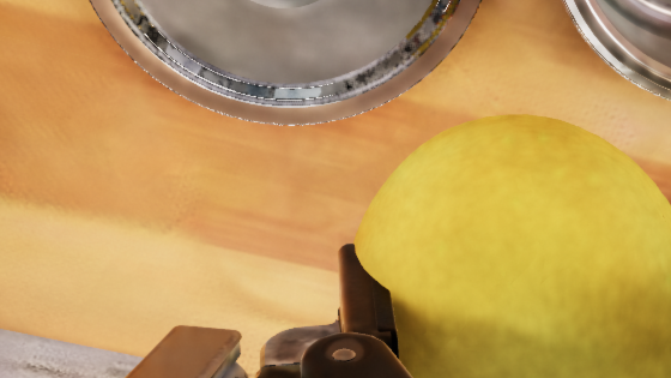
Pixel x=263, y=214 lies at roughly 0.268 m from the camera.
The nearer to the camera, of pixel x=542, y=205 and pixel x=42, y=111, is pixel x=542, y=205.
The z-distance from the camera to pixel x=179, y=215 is 0.269 m.
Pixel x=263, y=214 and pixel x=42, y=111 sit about 0.066 m from each other.
